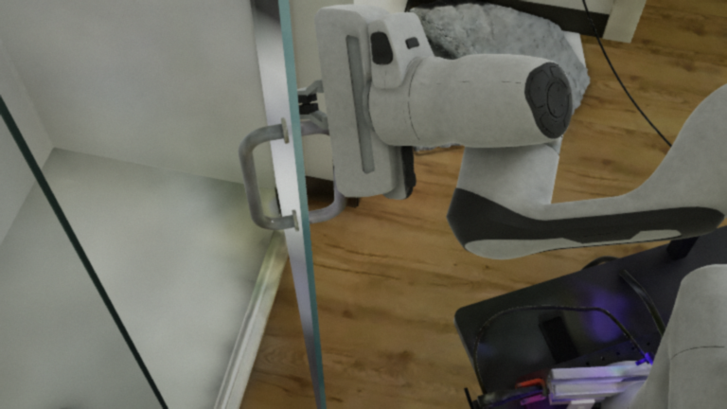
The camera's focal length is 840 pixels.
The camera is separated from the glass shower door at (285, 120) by 1.01 metres.
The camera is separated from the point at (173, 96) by 2.10 metres.
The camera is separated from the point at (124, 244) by 2.24 metres.
